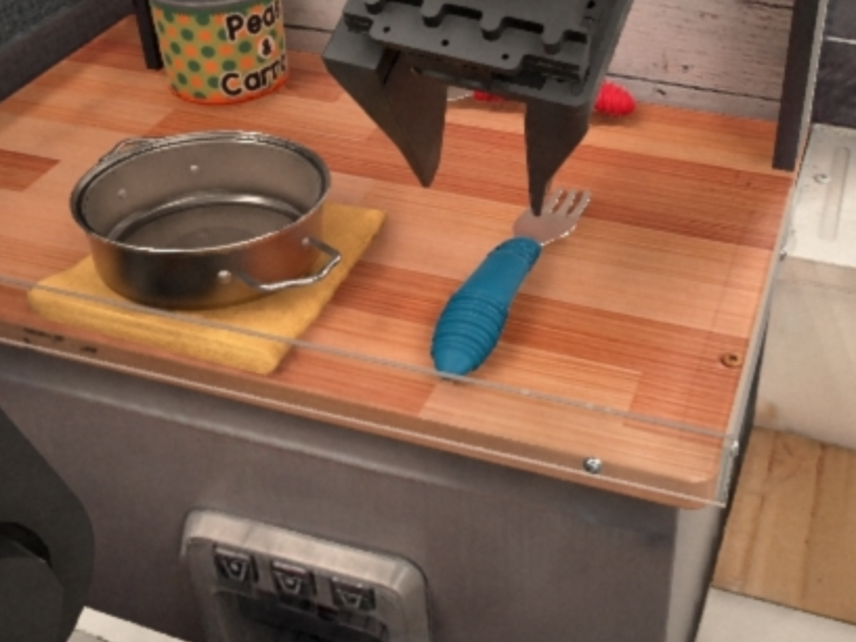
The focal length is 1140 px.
The direct distance between the fork at pixel column 498, row 286 and the silver metal pot at pixel column 185, row 202 works out to 0.16 m.
The real width of the silver metal pot at pixel column 185, row 202 is roughly 0.09 m.
